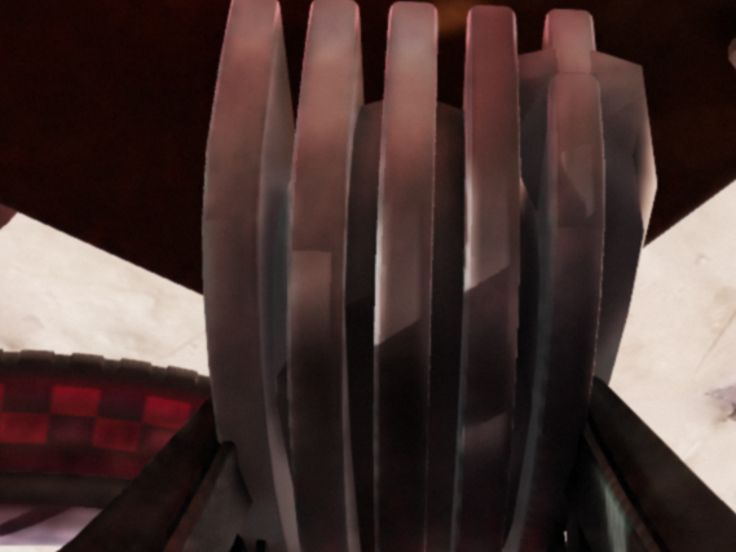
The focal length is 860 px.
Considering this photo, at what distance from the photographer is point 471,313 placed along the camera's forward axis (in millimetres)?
76

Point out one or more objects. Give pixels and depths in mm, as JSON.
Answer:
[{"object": "dark ribbed cylinder", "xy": [413, 396], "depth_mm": 76}]

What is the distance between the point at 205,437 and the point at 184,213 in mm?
71

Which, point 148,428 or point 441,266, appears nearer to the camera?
point 441,266

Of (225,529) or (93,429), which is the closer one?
(225,529)

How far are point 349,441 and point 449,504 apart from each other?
17 millimetres

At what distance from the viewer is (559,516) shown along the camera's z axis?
0.093 m

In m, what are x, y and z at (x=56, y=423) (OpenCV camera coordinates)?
(-0.088, 0.042, 0.247)

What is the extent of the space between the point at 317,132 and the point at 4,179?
8.6 centimetres

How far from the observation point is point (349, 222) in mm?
79

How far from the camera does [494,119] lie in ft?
0.261

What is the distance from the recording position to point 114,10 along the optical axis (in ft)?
0.398

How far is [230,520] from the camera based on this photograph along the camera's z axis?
0.082 meters

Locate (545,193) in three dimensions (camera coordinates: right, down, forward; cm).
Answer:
(1.7, -0.8, 8.3)

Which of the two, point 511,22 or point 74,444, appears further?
point 74,444

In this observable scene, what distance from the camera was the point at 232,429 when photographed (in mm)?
83

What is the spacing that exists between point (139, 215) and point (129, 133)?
0.017 m

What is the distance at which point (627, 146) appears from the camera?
8.4 cm
